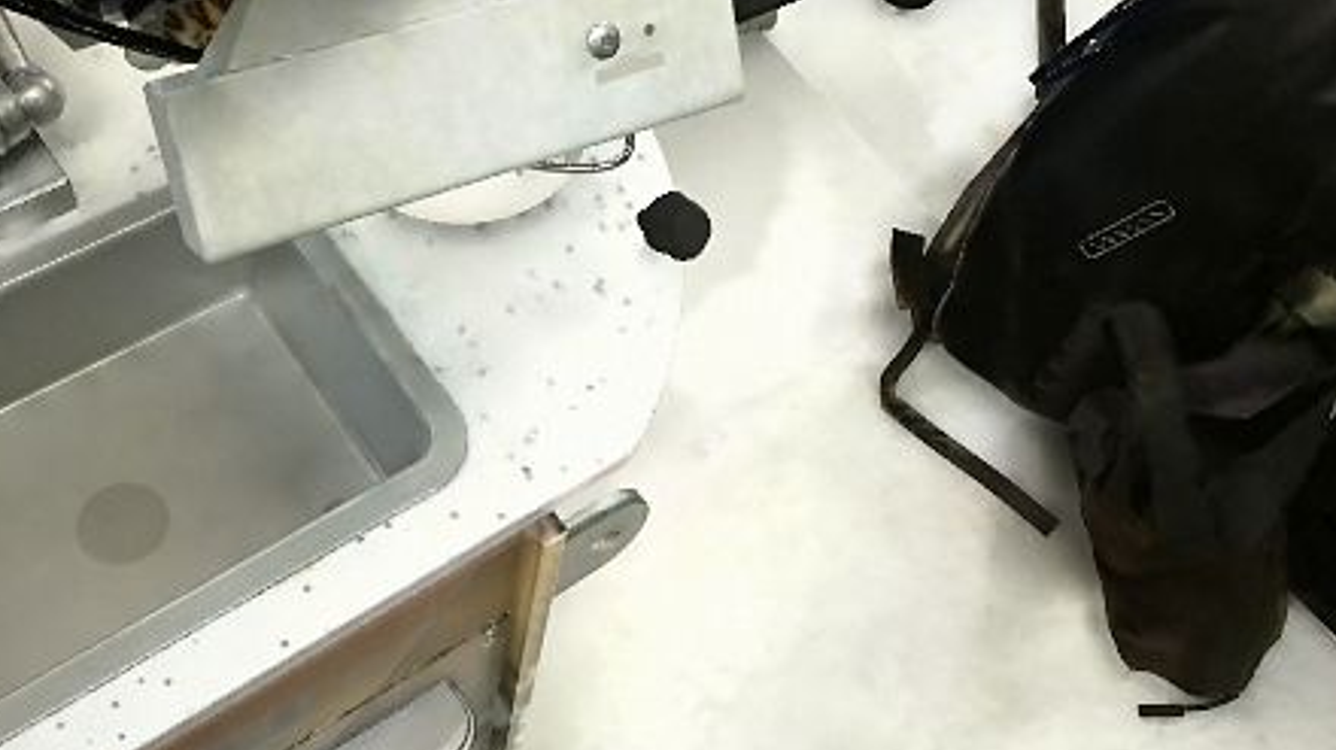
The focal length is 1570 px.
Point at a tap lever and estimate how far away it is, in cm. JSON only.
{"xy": [31, 92], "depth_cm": 63.4}
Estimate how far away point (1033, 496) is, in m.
1.303
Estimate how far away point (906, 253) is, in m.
1.392
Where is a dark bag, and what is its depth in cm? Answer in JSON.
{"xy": [1155, 466], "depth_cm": 115.6}
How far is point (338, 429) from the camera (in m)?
0.696
